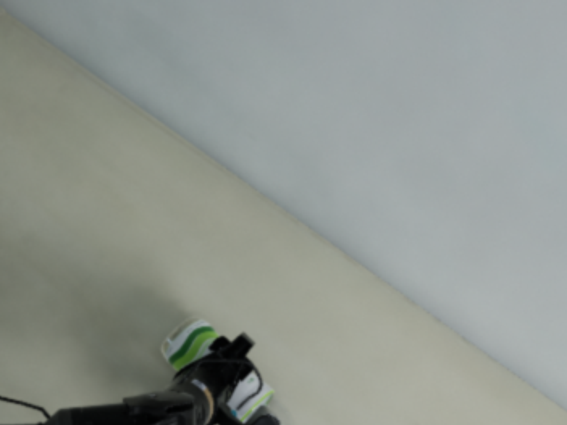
Input: Determine the additional camera distance of the spot at (267, 144) over the spot at (527, 42).
A: 25.5 cm
B: 54.4 cm
C: 79.5 cm
D: 37.3 cm
Output: D
Input: How far away from the viewer does the spot at (100, 68) sit?
A: 234.0 cm
B: 506.7 cm
C: 108.1 cm
Output: C
Input: Give the 3D distance separating the spot at (99, 202) and the spot at (527, 42).
A: 40.4 cm
B: 65.9 cm
C: 24.8 cm
Output: B
Input: I want the depth gap: how far behind the spot at (524, 70) is the spot at (99, 202)?
A: 43.6 cm
B: 68.7 cm
Output: A
Input: Is the spot at (231, 50) less than 100 cm away from where the picture was taken?
A: Yes
B: No
Output: A
Input: Tell me how far into the scene the spot at (65, 296) sits, measured from the camera.
A: 45.0 cm
B: 191.6 cm
C: 92.9 cm
D: 21.8 cm
Output: C
